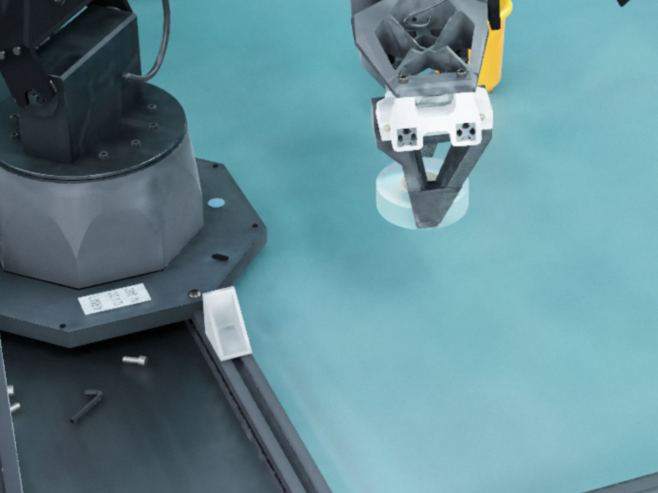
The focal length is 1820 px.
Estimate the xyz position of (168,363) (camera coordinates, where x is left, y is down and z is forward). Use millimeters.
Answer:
(94, 69, 1062)

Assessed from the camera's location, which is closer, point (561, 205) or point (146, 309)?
point (146, 309)

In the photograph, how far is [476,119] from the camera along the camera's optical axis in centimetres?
91.3

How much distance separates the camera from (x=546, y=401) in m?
1.03

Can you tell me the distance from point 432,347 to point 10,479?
1.128 ft

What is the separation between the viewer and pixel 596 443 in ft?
3.26

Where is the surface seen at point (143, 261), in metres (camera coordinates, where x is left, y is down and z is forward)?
(0.111, 0.009, 1.088)

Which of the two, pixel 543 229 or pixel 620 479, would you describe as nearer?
pixel 620 479

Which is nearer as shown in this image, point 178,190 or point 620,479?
point 620,479

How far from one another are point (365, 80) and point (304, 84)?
46 mm

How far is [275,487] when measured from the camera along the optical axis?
971 mm

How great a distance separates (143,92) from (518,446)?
32.8cm

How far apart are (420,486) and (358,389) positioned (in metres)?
0.09

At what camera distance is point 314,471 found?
0.95 meters

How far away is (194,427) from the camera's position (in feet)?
3.33

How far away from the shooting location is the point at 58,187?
104.8cm

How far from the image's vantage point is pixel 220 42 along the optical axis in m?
1.39
